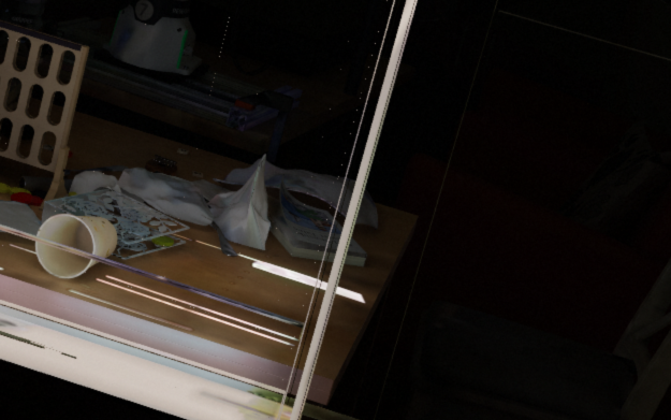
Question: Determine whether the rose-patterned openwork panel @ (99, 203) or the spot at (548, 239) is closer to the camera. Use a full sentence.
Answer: Of the two, the rose-patterned openwork panel @ (99, 203) and the spot at (548, 239), the one nearest the camera is the rose-patterned openwork panel @ (99, 203).

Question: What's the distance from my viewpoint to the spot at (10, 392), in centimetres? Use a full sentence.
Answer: The distance from the camera to the spot at (10, 392) is 363 centimetres.

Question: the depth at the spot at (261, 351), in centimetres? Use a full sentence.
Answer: The depth of the spot at (261, 351) is 217 centimetres.

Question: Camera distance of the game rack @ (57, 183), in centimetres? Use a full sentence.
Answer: As far as I can tell, the game rack @ (57, 183) is 249 centimetres from the camera.

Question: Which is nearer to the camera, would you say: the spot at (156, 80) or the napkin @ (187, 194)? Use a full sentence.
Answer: Between the spot at (156, 80) and the napkin @ (187, 194), the lens is nearest to the napkin @ (187, 194).

